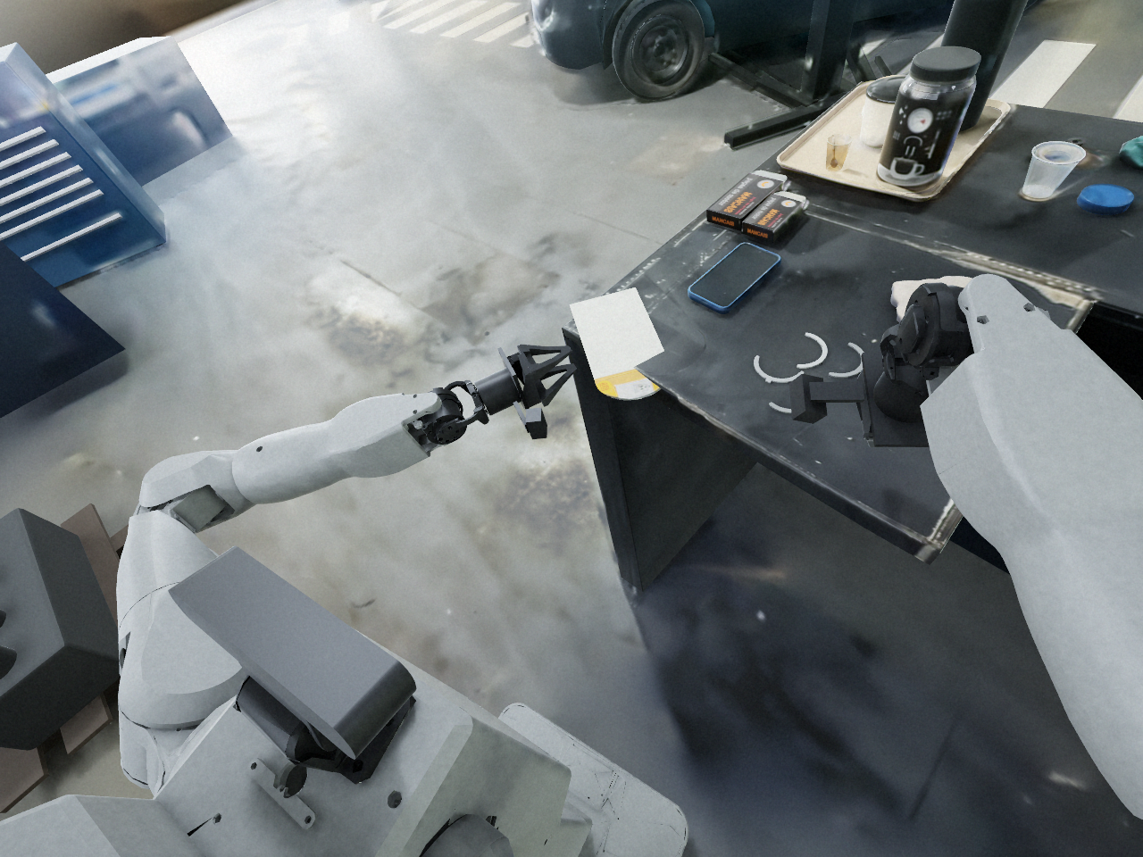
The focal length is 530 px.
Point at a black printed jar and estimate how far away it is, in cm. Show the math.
Location: (932, 120)
Edges: (890, 120), (955, 139)
Span in the image = sqrt((955 - 890)**2 + (139 - 120)**2) = 68 px
Real span ~ 10.5 cm
Depth = focal length * real span / span in the image = 530 * 10.5 / 68 = 81.8 cm
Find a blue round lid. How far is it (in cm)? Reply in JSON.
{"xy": [1104, 202], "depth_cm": 82.3}
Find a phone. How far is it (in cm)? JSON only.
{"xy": [735, 282], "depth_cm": 86.8}
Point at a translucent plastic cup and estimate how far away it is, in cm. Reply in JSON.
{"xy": [1048, 173], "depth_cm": 83.7}
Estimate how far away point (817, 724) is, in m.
1.429
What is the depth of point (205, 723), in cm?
46.5
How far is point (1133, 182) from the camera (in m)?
0.860
